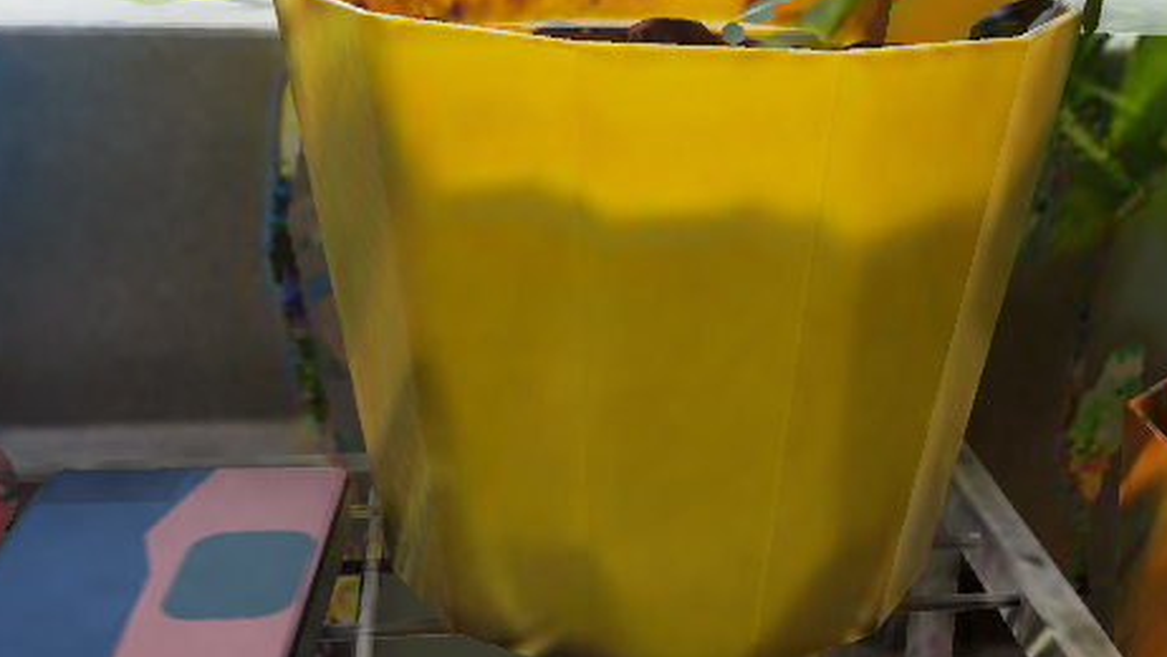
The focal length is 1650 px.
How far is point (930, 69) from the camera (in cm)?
35.4
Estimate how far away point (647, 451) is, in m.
0.378
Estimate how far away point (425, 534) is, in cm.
41.8
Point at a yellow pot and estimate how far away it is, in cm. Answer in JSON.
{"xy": [779, 377], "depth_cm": 37.2}
